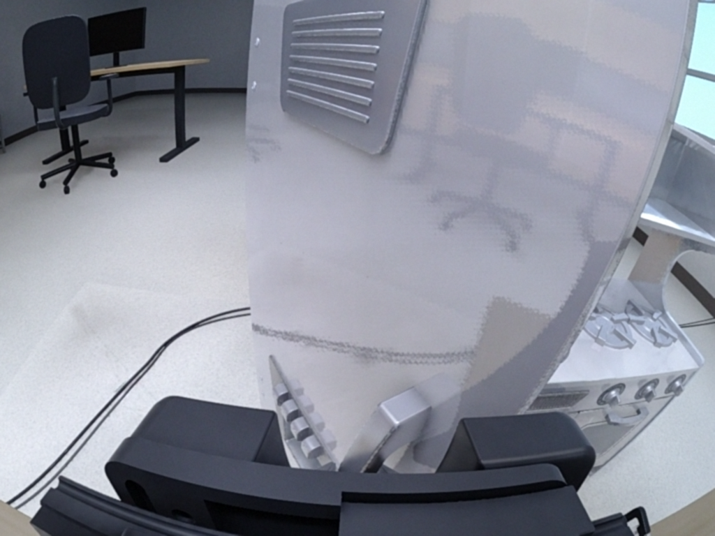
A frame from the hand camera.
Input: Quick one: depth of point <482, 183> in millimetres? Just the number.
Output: 81
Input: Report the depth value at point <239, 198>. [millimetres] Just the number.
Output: 1842
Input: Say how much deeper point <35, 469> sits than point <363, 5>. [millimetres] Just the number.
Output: 408
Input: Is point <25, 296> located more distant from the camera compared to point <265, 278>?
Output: Yes
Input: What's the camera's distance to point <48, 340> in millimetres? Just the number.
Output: 830
